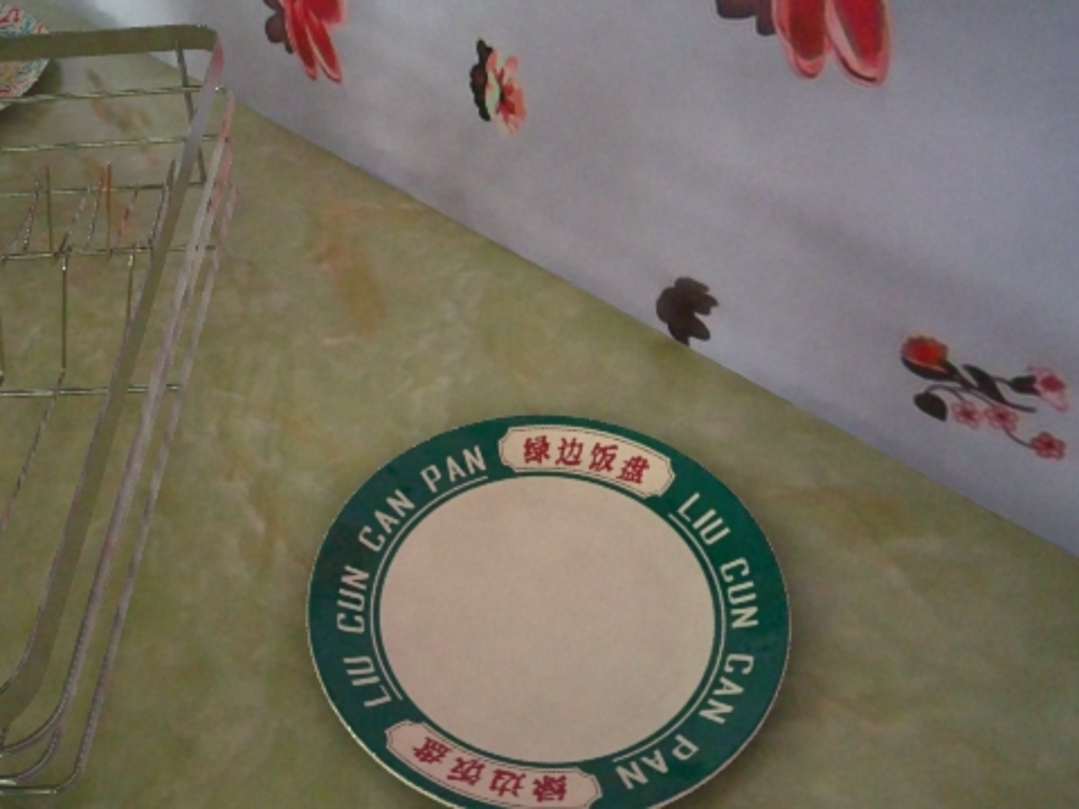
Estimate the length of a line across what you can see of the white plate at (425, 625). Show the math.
Actual span ≈ 18.1 cm
Edge pixels: (306, 611), (788, 611)
Span in the image = 788 - 306 = 482 px
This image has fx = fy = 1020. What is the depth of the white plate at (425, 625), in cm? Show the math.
Distance from the camera = focal length × actual span / span in the image = 1020 × 18.1 / 482 = 38.3 cm
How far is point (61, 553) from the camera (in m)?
0.30
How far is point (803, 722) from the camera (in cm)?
36.4
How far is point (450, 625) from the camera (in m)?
0.40
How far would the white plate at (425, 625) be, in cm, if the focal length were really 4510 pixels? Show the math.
Distance from the camera = focal length × actual span / span in the image = 4510 × 18.1 / 482 = 169.4 cm
